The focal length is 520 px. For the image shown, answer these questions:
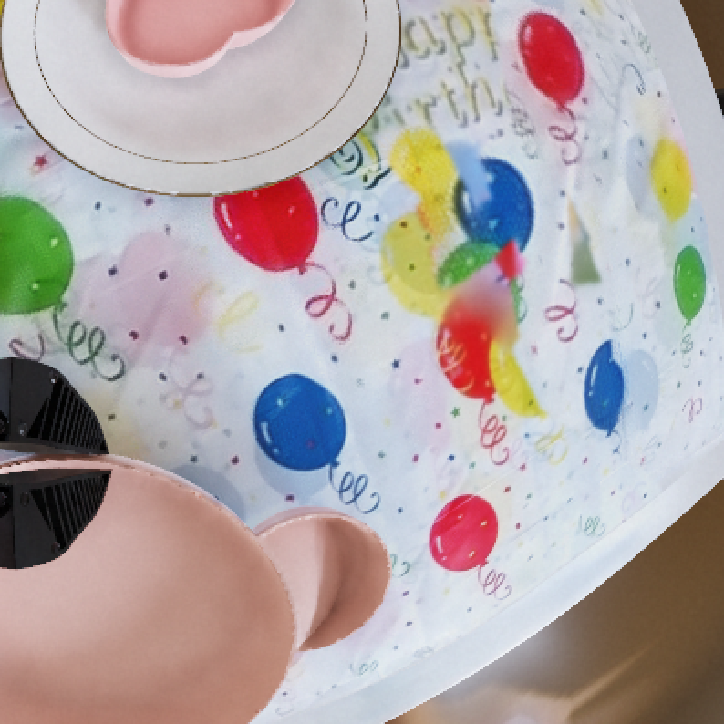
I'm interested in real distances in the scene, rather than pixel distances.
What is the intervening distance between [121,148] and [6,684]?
0.833 feet

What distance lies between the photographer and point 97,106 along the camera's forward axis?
0.526ft

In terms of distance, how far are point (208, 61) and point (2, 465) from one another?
0.16m

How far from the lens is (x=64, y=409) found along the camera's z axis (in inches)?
5.40

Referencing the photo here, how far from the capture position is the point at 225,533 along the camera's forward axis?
20.4cm

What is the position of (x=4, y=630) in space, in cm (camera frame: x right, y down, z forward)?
(-16.6, 12.5, 18.1)

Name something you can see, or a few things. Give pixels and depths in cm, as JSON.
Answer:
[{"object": "pink heart dish", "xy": [166, 15], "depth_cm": 16.3}]

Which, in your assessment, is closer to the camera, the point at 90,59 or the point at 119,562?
the point at 90,59

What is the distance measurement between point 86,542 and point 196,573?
2.00 inches

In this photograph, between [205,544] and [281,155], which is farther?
[205,544]

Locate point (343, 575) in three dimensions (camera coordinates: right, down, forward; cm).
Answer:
(-0.6, 9.4, 21.9)

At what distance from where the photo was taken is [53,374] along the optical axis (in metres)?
0.13

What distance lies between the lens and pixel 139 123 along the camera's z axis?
16.9 centimetres

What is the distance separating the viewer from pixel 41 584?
18.4 centimetres

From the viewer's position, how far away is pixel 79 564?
0.19 meters

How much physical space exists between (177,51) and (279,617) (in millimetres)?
236

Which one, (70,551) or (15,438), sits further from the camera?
(70,551)

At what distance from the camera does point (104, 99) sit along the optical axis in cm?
16.3
